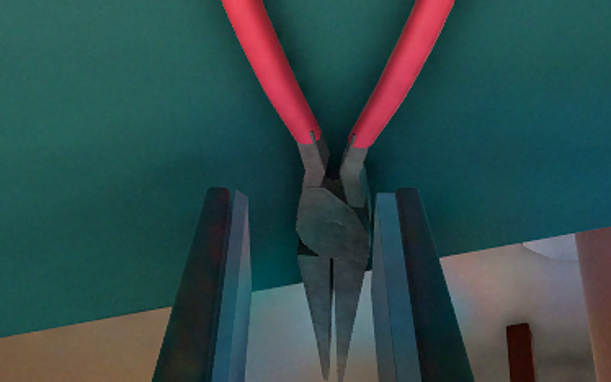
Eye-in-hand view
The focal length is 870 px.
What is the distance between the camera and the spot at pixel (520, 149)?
~14.7 cm.
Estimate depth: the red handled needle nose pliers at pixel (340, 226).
~15.3 cm.
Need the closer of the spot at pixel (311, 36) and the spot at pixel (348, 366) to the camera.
The spot at pixel (311, 36).
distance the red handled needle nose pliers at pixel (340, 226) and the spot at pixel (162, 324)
~111.4 cm.
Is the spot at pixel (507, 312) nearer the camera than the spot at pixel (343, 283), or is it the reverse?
The spot at pixel (343, 283).
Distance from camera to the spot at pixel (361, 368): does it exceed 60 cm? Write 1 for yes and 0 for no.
1
